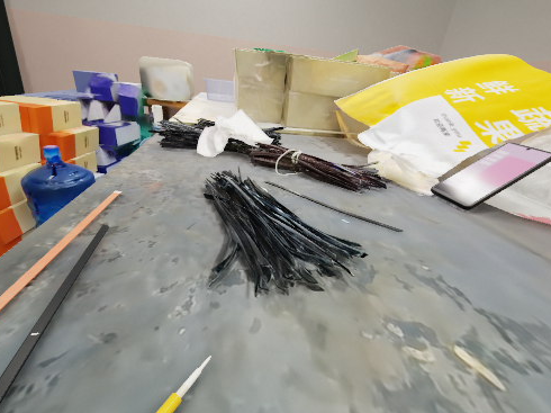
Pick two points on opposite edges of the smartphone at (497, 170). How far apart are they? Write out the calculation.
Actual size ≈ 16.7 cm
Opposite edges: (447, 200), (535, 148)
Apparent size = √((535 - 447)² + (200 - 148)²) = 102 px
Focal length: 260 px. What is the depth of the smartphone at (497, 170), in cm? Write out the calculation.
Depth = focal length × actual size / apparent size = 260 × 16.7 / 102 = 42.6 cm
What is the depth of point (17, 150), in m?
1.108
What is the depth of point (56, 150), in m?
1.077
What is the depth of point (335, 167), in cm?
45.8
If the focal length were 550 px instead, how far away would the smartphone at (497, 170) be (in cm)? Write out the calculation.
Depth = focal length × actual size / apparent size = 550 × 16.7 / 102 = 90.0 cm
